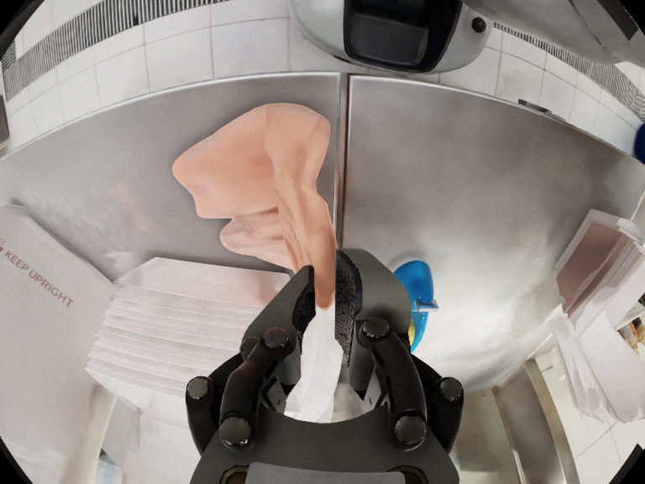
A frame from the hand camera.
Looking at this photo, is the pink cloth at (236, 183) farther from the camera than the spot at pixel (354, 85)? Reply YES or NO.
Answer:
YES
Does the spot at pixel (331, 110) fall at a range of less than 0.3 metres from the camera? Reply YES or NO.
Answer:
YES
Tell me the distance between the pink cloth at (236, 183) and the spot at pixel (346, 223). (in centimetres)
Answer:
~9.8 centimetres
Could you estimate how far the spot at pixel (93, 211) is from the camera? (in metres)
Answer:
~0.198 metres
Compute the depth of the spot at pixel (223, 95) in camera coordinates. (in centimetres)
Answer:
~15.4 centimetres
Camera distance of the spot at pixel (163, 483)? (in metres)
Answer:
~0.170 metres
